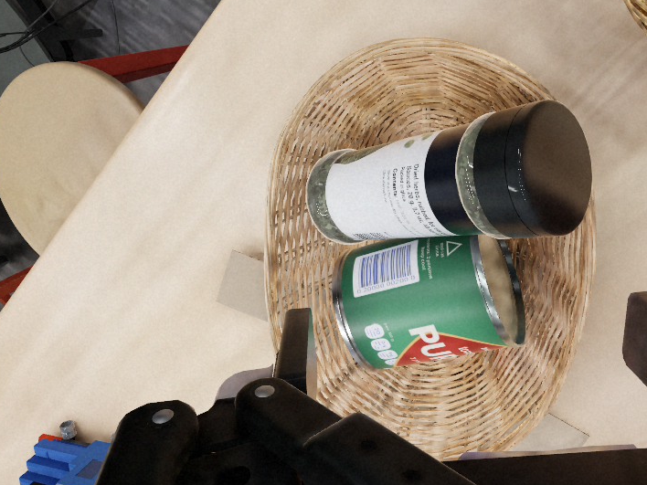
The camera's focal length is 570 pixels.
I want to know how far the green can at [388, 289] is from the camera.
Depth: 10.4 inches.
Say the depth of the spot at [609, 148].
10.7 inches.
What's the z-distance of the spot at [543, 317] from the camera?
The depth is 11.1 inches.
Estimate the camera's range to the spot at [58, 284].
Its depth is about 17.8 inches.
